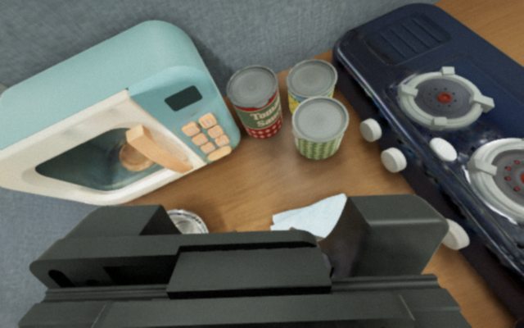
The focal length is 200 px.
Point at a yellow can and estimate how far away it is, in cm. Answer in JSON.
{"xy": [313, 84], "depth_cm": 25.2}
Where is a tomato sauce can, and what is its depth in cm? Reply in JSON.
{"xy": [256, 89], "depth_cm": 23.4}
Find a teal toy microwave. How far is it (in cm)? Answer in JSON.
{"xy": [135, 72], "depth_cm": 16.8}
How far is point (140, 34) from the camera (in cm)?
18.8
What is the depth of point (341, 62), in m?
0.267
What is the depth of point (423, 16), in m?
0.267
